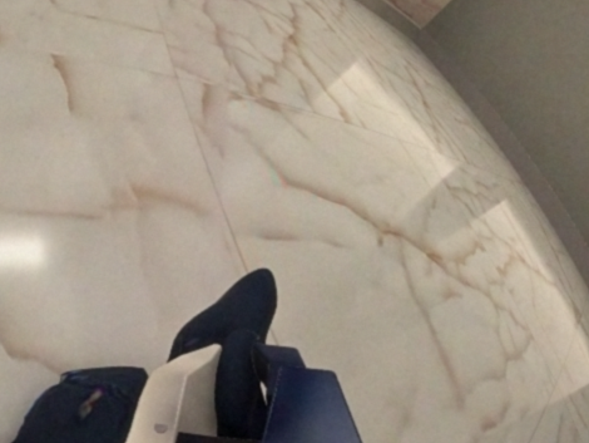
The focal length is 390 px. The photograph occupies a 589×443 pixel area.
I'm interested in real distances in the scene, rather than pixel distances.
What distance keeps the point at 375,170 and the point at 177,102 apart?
0.338 metres

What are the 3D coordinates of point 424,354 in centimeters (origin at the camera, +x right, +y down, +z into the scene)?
(14.8, 15.3, 41.7)

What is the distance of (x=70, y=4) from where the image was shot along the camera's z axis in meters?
0.388

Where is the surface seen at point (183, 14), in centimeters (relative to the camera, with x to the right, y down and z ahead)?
(-17.7, -32.3, 54.4)

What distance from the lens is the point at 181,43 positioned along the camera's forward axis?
48.8cm

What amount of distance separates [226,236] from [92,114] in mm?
170

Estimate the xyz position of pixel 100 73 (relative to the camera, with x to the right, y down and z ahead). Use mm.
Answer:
(-204, -153, 358)

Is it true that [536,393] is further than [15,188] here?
Yes

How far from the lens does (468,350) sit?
48.0 cm

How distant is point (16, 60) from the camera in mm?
293

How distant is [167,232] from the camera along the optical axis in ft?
1.003

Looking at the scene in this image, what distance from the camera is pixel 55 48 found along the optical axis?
1.099 feet

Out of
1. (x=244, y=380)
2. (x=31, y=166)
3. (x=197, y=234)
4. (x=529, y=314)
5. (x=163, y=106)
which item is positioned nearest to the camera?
(x=244, y=380)

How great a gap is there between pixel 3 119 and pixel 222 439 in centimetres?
31.8

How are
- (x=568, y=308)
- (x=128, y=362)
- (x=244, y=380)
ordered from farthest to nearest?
(x=568, y=308) > (x=128, y=362) > (x=244, y=380)

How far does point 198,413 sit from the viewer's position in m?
0.090

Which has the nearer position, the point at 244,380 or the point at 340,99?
the point at 244,380

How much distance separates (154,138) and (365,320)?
0.277 metres

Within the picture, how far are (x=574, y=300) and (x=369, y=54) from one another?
108.8 cm

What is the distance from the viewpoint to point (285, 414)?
7.6 centimetres

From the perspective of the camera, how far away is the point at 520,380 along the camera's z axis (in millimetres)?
529

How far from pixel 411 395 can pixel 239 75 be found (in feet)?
1.522

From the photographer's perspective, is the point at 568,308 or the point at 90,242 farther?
the point at 568,308
